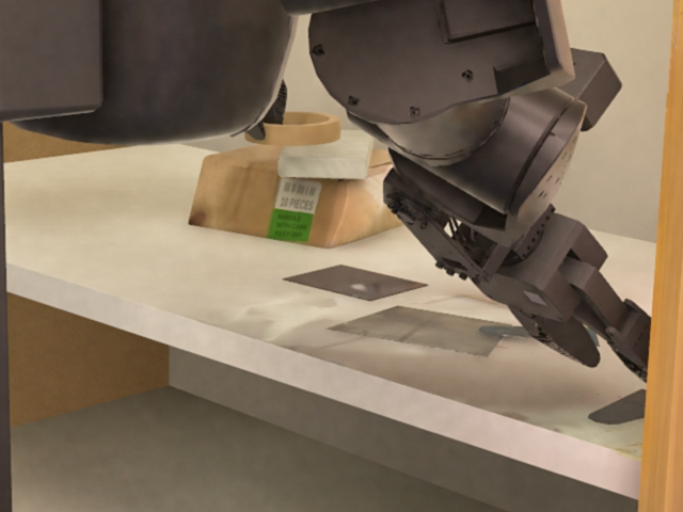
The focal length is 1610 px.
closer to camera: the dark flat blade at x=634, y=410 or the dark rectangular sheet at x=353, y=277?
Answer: The dark flat blade
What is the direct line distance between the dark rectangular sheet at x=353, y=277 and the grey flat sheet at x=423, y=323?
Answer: 0.16 m
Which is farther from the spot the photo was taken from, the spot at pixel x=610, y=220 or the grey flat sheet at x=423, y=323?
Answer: The spot at pixel x=610, y=220
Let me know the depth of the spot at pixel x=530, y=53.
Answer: 0.72 m
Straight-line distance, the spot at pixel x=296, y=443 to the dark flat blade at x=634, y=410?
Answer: 1.00 m
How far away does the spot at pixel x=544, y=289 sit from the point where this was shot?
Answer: 1.03 m
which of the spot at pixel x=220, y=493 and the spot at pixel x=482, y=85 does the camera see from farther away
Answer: The spot at pixel x=220, y=493
